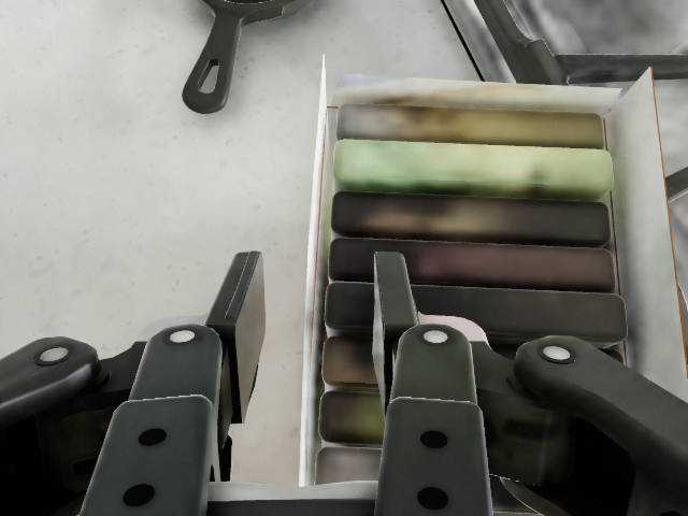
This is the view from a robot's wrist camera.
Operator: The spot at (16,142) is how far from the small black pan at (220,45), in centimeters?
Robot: 11.4
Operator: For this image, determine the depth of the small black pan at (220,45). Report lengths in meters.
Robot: 0.296
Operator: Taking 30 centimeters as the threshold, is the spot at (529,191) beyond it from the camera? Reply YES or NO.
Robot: NO
